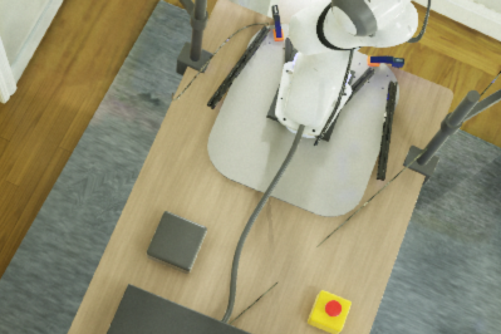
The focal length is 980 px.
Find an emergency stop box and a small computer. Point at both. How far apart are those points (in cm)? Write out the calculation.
Emergency stop box: pixel (338, 308), depth ≈ 231.4 cm
Small computer: pixel (187, 239), depth ≈ 236.6 cm
Offset in the image plane ≈ 39.4 cm
Depth offset = 236.6 - 231.4 = 5.2 cm
Total distance = √(offset in the image plane² + depth offset²) = √(39.4² + 5.2²) = 39.7 cm
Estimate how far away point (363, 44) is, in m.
2.054
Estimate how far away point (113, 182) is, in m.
3.231
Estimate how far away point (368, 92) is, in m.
2.562
